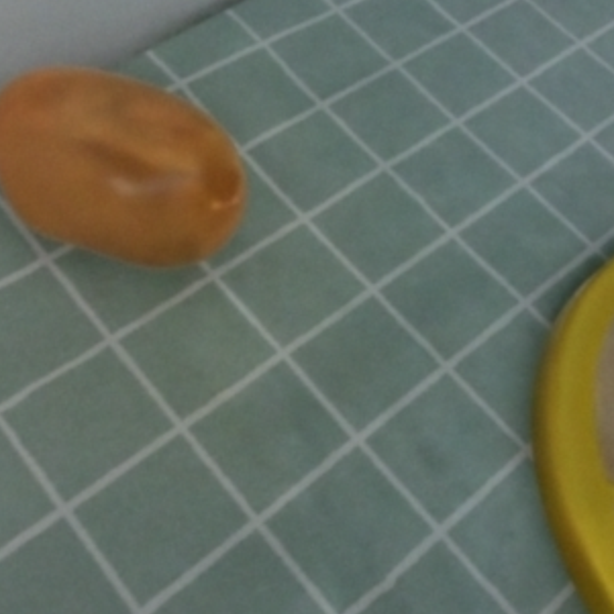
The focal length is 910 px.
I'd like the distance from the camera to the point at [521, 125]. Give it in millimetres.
419
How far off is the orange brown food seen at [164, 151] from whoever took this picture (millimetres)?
283
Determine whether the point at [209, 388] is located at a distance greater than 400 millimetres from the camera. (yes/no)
no
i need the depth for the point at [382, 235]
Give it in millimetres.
367
